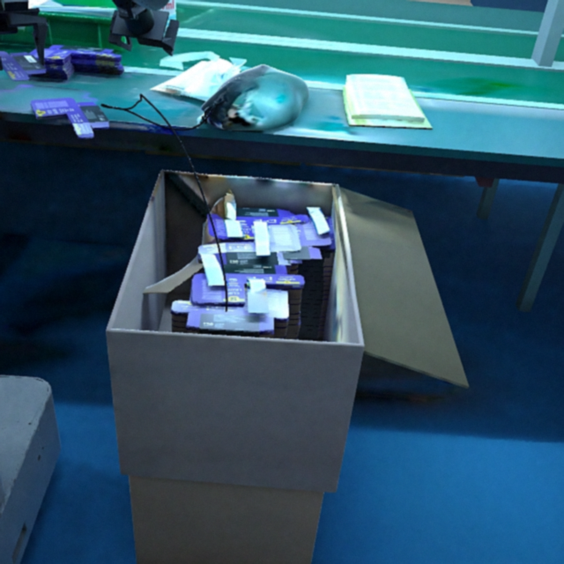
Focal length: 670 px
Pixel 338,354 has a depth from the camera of 3.4 feet.
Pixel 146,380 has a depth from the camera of 3.5 feet.
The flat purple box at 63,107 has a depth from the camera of 4.7 feet.
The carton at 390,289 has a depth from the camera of 4.0 feet.
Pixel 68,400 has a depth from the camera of 5.8 feet.
